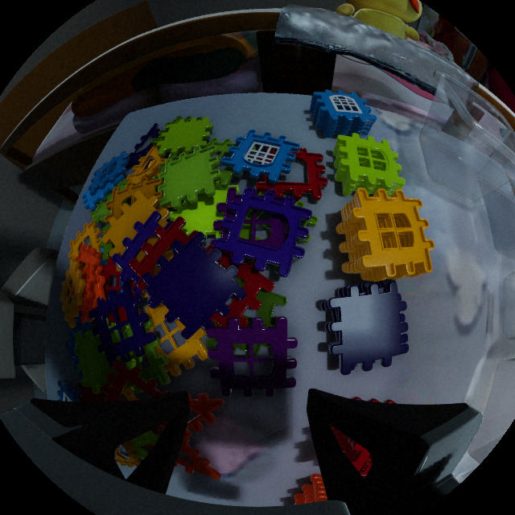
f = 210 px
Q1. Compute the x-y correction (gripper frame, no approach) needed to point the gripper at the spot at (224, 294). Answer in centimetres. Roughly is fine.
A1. 1 to the left / 5 up

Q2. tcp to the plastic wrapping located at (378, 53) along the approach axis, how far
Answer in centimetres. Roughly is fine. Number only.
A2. 2

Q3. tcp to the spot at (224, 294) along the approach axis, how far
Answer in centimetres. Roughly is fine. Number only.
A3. 4

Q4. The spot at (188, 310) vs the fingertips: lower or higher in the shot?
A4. higher

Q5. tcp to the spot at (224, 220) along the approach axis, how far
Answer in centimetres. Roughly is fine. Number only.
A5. 4

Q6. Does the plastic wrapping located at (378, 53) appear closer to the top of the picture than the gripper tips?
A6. yes

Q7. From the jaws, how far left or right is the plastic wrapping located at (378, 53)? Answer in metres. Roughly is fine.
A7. 0.14 to the right

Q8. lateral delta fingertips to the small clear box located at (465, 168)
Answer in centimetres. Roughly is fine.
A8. 18 to the right

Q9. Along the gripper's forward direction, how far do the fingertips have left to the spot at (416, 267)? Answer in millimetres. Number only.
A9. 13

